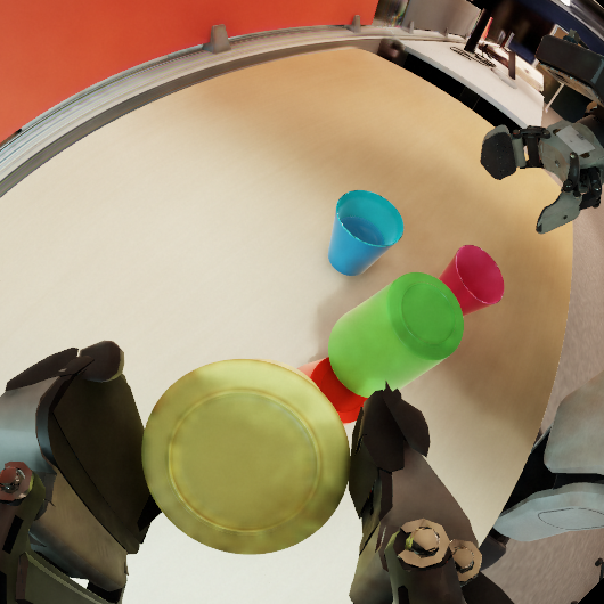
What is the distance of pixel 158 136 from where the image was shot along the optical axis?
0.405 metres

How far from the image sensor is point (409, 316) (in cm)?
15.2

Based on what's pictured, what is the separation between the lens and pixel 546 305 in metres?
0.407

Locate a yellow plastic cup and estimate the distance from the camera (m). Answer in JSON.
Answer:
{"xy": [222, 486], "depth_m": 0.060}

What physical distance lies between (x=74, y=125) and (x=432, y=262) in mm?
662

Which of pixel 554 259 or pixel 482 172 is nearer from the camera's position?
pixel 554 259

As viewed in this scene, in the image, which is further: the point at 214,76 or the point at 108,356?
the point at 214,76

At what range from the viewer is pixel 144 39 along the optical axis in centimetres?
35.1

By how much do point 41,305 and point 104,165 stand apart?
0.810 ft

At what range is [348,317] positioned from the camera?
20.7cm

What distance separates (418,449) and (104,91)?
0.681 metres

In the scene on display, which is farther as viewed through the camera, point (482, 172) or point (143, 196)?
point (482, 172)

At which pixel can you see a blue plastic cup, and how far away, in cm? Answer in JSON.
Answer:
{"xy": [356, 210], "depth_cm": 32.6}

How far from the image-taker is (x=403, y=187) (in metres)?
0.442

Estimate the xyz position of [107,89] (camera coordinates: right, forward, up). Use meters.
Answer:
(-0.375, 0.382, 0.418)

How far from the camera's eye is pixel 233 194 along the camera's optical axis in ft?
1.223

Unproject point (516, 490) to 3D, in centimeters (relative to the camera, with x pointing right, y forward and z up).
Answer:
(54.1, 49.4, -46.8)

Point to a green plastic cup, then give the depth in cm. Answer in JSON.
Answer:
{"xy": [409, 328], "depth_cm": 14.9}

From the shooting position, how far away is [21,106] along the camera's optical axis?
10.08 inches

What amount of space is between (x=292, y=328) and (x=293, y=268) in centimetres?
7.4
